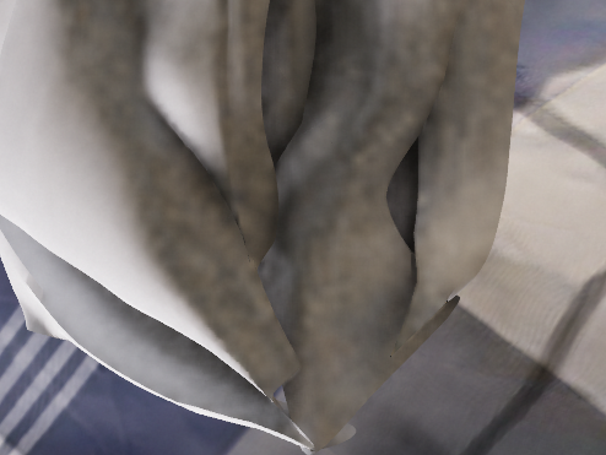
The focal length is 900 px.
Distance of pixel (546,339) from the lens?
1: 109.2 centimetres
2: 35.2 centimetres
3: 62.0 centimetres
2
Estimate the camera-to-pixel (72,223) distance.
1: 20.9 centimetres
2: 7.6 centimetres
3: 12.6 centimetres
1
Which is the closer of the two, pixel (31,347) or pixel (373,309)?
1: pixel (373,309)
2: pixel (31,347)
1
